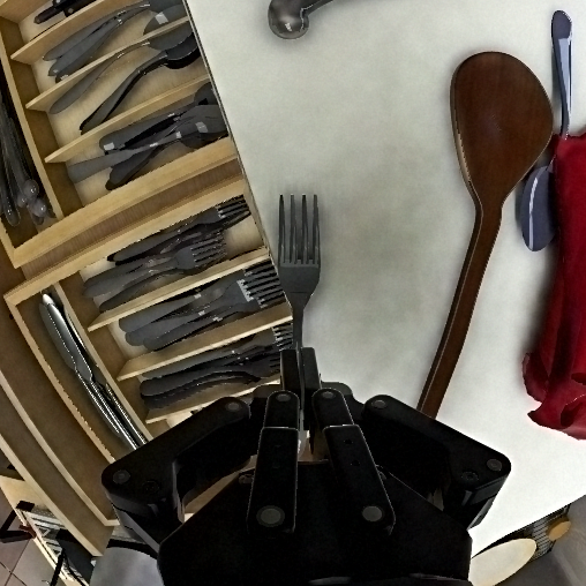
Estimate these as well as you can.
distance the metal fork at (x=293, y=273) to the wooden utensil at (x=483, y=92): 0.147m
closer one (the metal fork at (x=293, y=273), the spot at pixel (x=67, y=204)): the metal fork at (x=293, y=273)
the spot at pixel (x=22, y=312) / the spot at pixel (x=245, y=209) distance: 0.283m
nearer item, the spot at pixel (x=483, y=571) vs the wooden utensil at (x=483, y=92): the wooden utensil at (x=483, y=92)
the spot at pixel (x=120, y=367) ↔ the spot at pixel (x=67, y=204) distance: 0.199m
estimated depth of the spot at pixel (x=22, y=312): 0.358m
